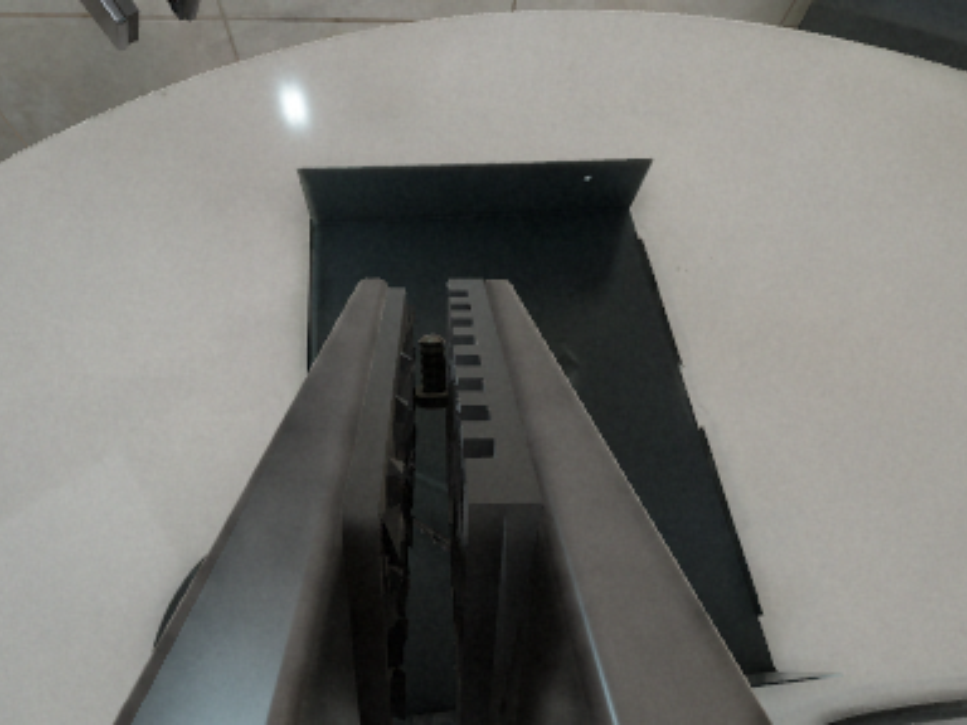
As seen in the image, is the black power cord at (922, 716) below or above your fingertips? Below.
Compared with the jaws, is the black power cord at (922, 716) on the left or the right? Right.
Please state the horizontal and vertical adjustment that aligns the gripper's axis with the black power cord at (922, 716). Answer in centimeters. 17.4 centimeters right and 17.1 centimeters down.
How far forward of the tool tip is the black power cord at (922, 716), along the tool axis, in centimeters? 5.0 centimeters.
